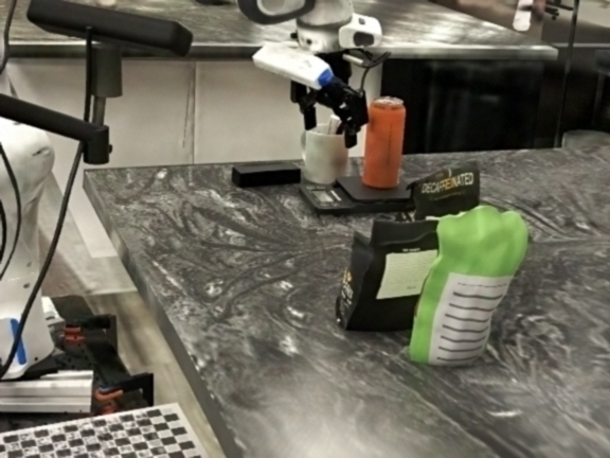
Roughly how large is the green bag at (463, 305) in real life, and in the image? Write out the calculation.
Actual size ≈ 20.5 cm
Edge pixels: (447, 365), (490, 206)
Size in the image = √((490 − 447)² + (365 − 206)²) = 165 px
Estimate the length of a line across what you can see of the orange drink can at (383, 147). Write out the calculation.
Actual size ≈ 16.7 cm
Edge pixels: (380, 190), (387, 96)
Size in the image = √((387 − 380)² + (190 − 96)²) = 94 px
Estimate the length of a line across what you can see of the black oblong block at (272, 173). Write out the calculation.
Actual size ≈ 12.6 cm
Edge pixels: (232, 177), (300, 171)
Size in the image = √((300 − 232)² + (177 − 171)²) = 68 px
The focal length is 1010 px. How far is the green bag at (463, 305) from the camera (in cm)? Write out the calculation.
Depth = focal length × actual size / size in the image = 1010 × 20.5 / 165 = 125.5 cm
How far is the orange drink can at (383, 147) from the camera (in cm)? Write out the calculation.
Depth = focal length × actual size / size in the image = 1010 × 16.7 / 94 = 179.4 cm
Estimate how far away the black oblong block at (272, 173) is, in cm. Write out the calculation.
Depth = focal length × actual size / size in the image = 1010 × 12.6 / 68 = 187.1 cm
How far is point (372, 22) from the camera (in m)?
1.573
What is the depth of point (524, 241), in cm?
123.4
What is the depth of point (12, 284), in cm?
145.3
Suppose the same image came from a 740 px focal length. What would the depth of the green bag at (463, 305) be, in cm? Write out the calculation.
Depth = focal length × actual size / size in the image = 740 × 20.5 / 165 = 91.9 cm
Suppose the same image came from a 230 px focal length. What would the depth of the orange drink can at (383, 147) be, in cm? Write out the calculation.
Depth = focal length × actual size / size in the image = 230 × 16.7 / 94 = 40.9 cm
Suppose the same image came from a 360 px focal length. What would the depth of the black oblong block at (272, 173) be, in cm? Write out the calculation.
Depth = focal length × actual size / size in the image = 360 × 12.6 / 68 = 66.7 cm
